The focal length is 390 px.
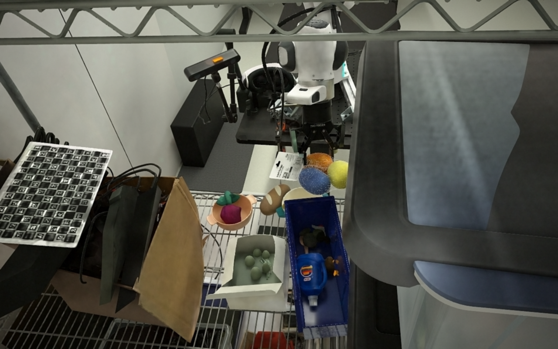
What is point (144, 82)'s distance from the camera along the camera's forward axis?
196.5cm

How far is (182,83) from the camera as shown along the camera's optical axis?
249.4 centimetres

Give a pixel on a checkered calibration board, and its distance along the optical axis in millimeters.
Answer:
(37, 190), 888 millimeters

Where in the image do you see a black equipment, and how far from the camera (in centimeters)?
[143,221], 87.4 centimeters

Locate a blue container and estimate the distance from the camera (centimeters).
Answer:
(313, 281), 95.9 centimeters

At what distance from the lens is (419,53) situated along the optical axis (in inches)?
26.92

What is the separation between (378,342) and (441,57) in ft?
1.57

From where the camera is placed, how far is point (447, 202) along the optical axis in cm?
43.8

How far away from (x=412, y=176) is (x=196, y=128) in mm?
1909

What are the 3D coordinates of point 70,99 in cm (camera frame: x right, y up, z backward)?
(-73.9, 26.5, -139.5)

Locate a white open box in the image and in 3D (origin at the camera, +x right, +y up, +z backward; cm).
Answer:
(263, 272), at (-3.9, -23.8, -95.7)

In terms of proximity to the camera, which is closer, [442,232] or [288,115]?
[442,232]

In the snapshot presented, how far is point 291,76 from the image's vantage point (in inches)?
55.89

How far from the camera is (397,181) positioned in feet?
1.52

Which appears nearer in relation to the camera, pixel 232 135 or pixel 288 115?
pixel 288 115

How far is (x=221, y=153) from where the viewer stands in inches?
98.66

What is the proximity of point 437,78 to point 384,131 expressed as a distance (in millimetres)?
168

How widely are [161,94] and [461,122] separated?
1.91 meters

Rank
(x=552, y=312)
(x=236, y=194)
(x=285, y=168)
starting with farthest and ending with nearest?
(x=236, y=194)
(x=285, y=168)
(x=552, y=312)

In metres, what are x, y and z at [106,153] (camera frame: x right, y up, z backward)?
(-0.442, 0.054, -1.004)

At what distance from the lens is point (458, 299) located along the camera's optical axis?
357 mm
